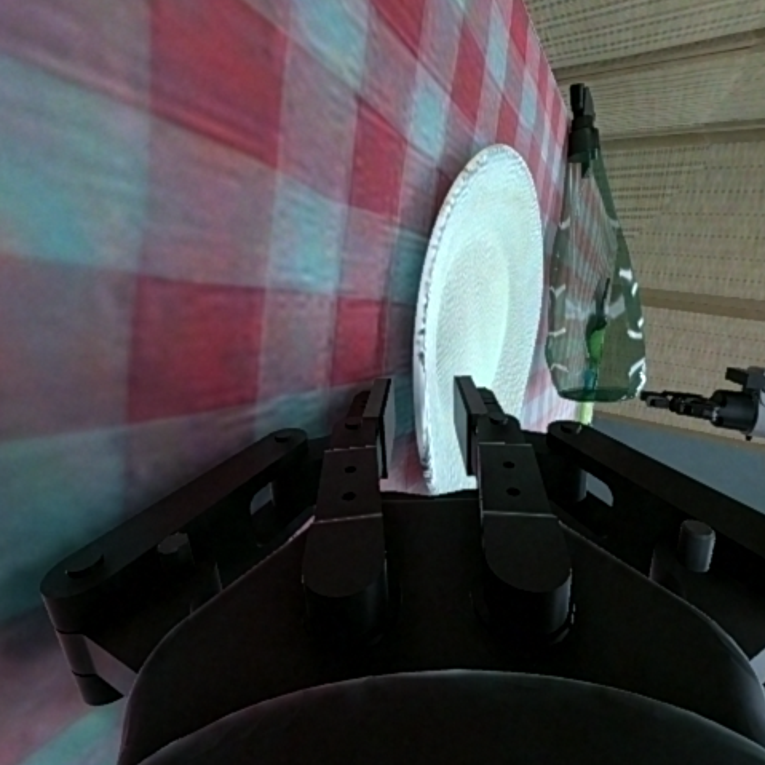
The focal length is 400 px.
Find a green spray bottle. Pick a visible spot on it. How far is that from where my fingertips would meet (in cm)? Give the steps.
Where the fingertips would meet: pixel (424, 408), depth ≈ 15.3 cm
Green spray bottle: pixel (586, 328), depth ≈ 36.8 cm
Ahead = object depth − fingertip depth = 36.8 − 15.3 = 21.5 cm
Right of the fingertips ≈ 15.7 cm
Down from the fingertips ≈ -4.2 cm
Total distance = √(ahead² + right² + down²) = √(21.5² + 15.7² + (-4.2)²) = 27.0 cm
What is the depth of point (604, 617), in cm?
5.7
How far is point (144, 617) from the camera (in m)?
0.067
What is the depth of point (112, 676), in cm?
6.4
